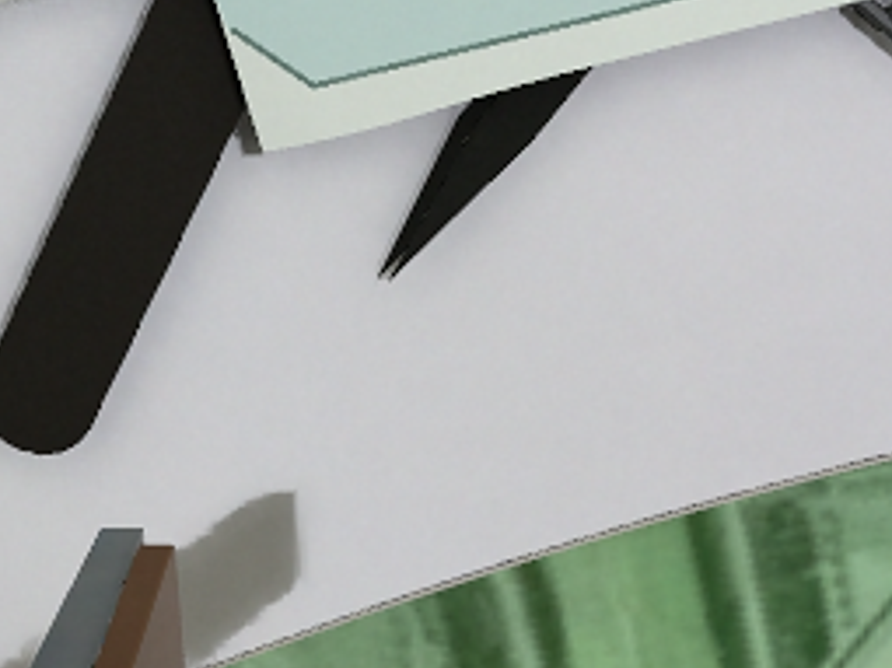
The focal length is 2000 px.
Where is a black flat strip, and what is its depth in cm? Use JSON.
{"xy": [78, 344], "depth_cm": 32.0}
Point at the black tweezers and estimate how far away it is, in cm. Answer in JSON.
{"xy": [491, 138], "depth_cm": 30.7}
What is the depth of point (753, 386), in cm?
32.6
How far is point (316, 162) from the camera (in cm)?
31.2
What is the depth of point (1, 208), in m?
0.315
